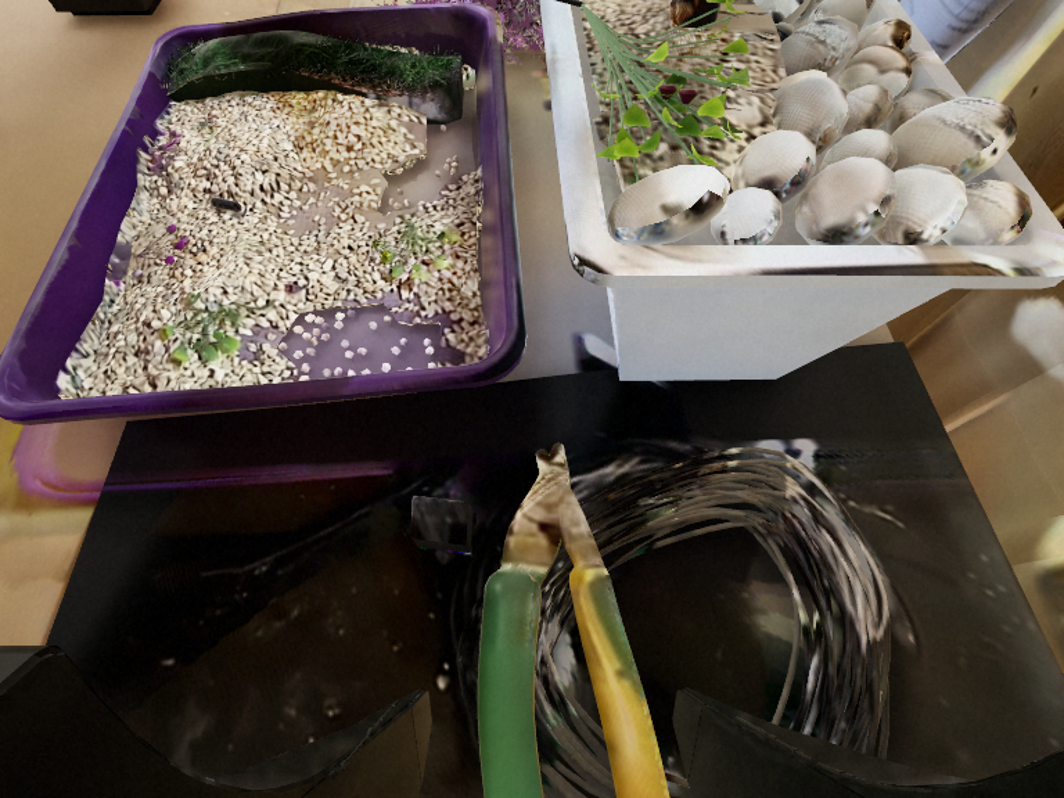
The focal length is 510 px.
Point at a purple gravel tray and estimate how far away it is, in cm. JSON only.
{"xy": [473, 36], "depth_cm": 36.0}
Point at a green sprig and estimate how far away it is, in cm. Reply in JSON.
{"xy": [635, 118], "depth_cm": 16.1}
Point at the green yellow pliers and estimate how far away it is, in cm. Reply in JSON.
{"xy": [518, 586], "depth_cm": 17.3}
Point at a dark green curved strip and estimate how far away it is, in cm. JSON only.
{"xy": [299, 51], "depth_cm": 32.9}
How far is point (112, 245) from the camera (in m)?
0.281
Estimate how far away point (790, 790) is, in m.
0.075
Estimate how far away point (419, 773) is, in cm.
11.3
